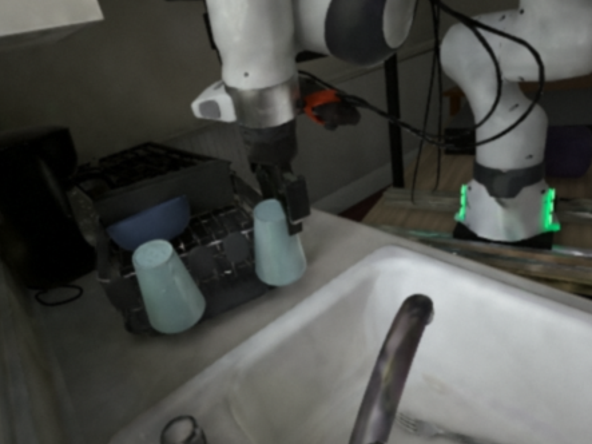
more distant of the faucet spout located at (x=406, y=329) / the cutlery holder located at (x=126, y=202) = the cutlery holder
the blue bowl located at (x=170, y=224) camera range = 73.0 cm
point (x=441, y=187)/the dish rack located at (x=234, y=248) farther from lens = point (x=441, y=187)
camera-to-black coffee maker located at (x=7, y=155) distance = 71.7 cm
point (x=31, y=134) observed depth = 75.5 cm
